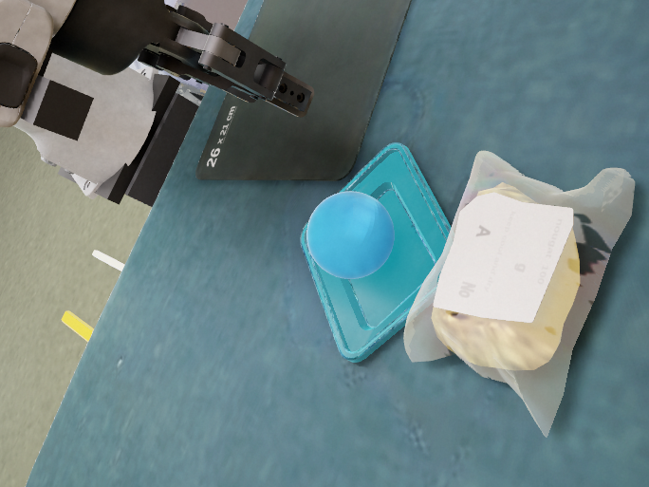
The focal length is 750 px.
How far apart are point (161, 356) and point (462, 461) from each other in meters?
0.37

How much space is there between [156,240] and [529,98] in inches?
17.95

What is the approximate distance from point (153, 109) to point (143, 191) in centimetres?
10.1

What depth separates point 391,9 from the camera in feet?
2.19

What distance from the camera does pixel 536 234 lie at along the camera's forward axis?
423 millimetres

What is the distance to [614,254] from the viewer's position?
0.42m

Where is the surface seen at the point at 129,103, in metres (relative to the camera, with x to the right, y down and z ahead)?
(-0.236, -0.169, 0.912)

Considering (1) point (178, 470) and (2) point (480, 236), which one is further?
(1) point (178, 470)

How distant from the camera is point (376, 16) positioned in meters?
0.68

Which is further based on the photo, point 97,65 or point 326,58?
point 326,58

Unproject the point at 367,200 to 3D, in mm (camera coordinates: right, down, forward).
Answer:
(30, -30, 521)

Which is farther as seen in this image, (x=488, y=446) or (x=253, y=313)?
(x=253, y=313)

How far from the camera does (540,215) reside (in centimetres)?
42.6

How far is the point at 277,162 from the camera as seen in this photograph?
70.2 cm

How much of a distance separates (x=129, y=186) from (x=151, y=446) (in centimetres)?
36.7

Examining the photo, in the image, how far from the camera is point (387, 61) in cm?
64.1

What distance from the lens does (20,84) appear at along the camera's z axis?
15.53 inches
